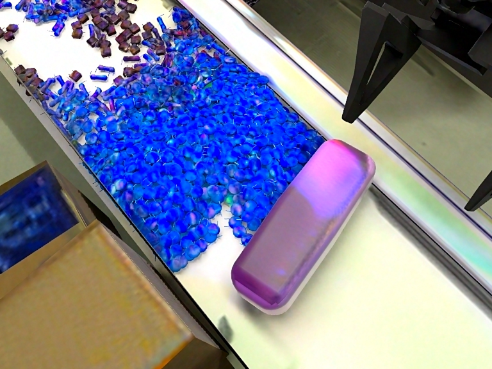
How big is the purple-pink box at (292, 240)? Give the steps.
Actual size ≈ 15.3 cm
Endpoints: (250, 302), (356, 148)
Size in the image = √((356 − 250)² + (302 − 148)²) = 187 px
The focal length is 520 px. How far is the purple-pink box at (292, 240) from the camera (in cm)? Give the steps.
Distance = focal length × actual size / size in the image = 520 × 15.3 / 187 = 42.5 cm
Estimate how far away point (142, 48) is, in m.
0.538
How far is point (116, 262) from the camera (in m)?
0.317
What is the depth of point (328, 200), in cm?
40.7
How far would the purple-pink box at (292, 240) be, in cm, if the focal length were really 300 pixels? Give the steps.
Distance = focal length × actual size / size in the image = 300 × 15.3 / 187 = 24.5 cm
